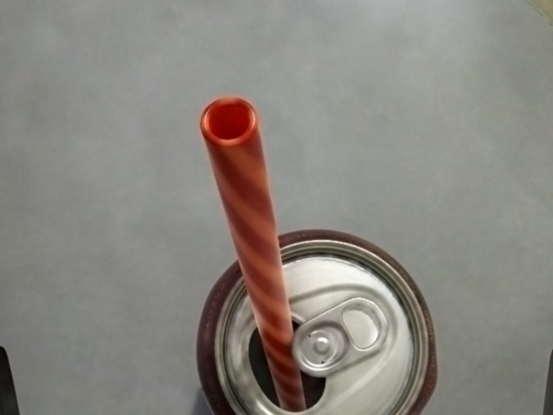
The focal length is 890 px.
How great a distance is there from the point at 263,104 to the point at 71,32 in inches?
3.31

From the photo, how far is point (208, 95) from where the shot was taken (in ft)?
1.20

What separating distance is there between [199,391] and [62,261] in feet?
0.24

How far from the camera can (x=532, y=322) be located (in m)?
0.35

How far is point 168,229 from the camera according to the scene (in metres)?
0.36

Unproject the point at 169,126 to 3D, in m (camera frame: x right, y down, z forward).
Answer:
(-0.043, -0.033, 0.364)

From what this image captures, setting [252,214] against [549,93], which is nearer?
[252,214]

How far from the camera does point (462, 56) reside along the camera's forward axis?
0.37 metres

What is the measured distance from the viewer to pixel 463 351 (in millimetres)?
350

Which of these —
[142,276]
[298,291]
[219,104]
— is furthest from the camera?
[142,276]

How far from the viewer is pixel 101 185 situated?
358 mm

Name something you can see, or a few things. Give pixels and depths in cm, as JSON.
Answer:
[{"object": "red straw", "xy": [233, 123], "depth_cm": 14.0}]

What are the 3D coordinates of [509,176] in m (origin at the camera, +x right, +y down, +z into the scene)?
(0.096, -0.013, 0.364)

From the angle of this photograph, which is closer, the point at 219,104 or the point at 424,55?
the point at 219,104

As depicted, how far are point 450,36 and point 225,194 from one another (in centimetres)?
25.2

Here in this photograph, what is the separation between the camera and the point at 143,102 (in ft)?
1.20

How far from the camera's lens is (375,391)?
9.05 inches

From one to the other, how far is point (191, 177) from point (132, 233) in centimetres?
3.2
